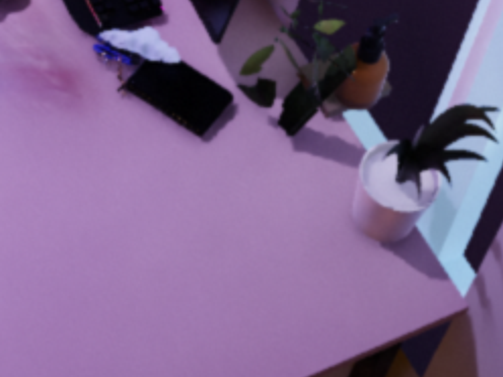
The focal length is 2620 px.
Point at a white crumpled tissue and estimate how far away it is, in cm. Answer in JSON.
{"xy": [153, 49], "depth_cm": 451.7}
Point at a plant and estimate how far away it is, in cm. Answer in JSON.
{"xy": [384, 201], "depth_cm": 437.3}
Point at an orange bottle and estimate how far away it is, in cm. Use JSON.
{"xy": [372, 67], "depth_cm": 449.6}
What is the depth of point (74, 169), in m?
4.40
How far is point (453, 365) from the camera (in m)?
4.56
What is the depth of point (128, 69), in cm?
453.6
